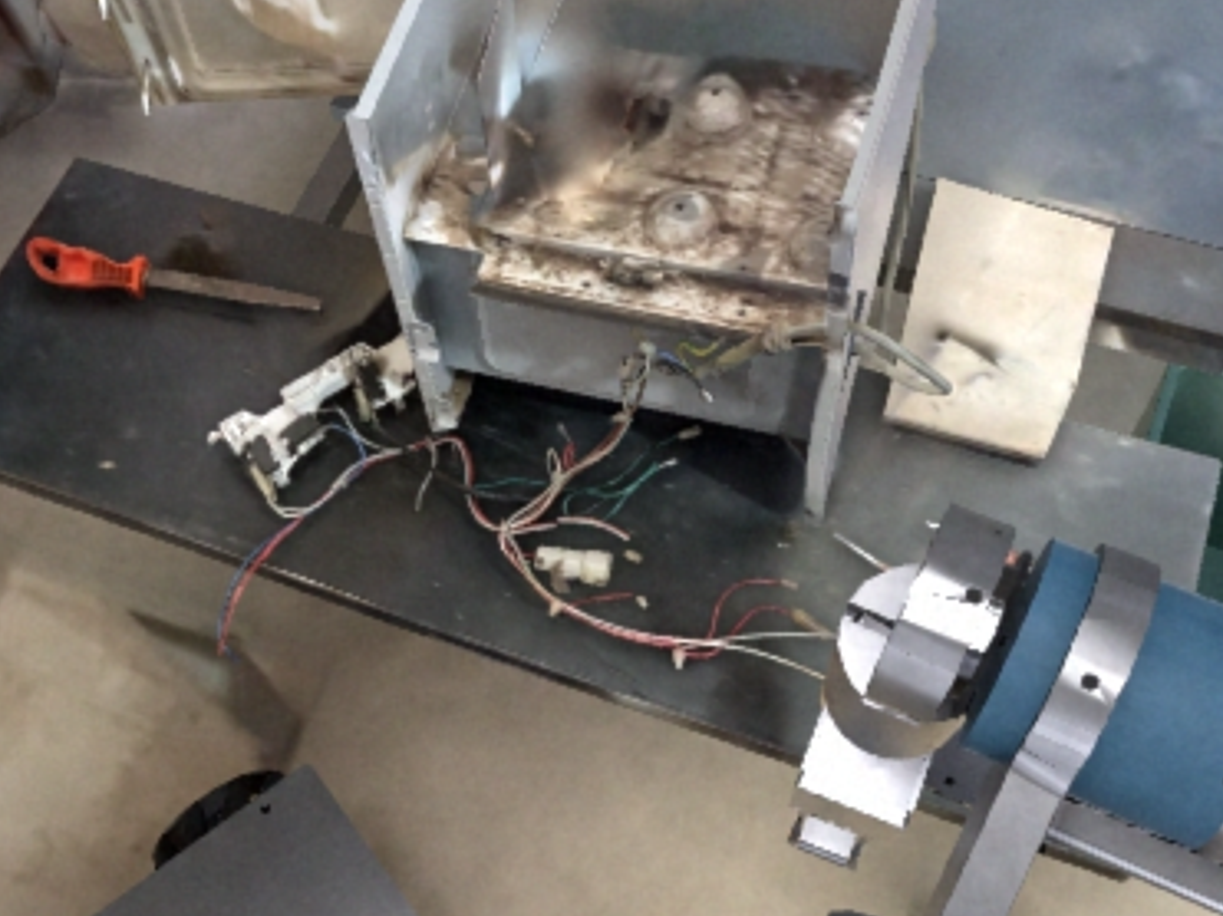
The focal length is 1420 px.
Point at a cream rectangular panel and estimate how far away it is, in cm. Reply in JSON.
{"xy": [990, 261], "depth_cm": 99.2}
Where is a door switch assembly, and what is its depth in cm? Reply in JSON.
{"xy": [265, 449], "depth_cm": 97.8}
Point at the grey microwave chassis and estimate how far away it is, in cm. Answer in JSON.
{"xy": [776, 77], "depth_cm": 83.1}
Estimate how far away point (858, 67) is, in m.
0.827
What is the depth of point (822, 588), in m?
0.908
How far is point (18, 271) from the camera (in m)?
1.116
